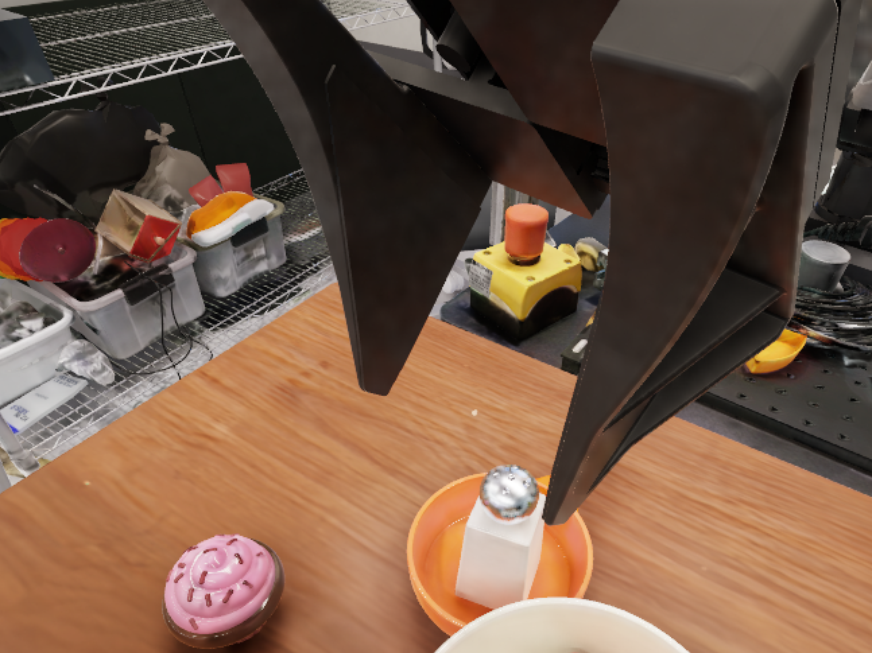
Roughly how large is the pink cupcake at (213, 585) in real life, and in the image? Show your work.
Physical size ≈ 4.7 cm
Edges: (178, 560), (265, 623)
Size in pixels = sqrt((265 - 178)^2 + (623 - 560)^2) = 107 px
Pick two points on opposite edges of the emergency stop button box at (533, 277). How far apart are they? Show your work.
Physical size ≈ 10.0 cm
Edges: (491, 246), (576, 308)
Size in pixels = sqrt((576 - 491)^2 + (308 - 246)^2) = 105 px
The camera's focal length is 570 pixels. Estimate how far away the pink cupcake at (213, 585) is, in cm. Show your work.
Depth = focal length * physical size / size in pixels = 570 * 4.7 / 107 = 25.0 cm
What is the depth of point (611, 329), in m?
0.10
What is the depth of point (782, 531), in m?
0.32
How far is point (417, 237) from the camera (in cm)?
16.8
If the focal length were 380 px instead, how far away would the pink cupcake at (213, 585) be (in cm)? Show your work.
Depth = focal length * physical size / size in pixels = 380 * 4.7 / 107 = 16.7 cm
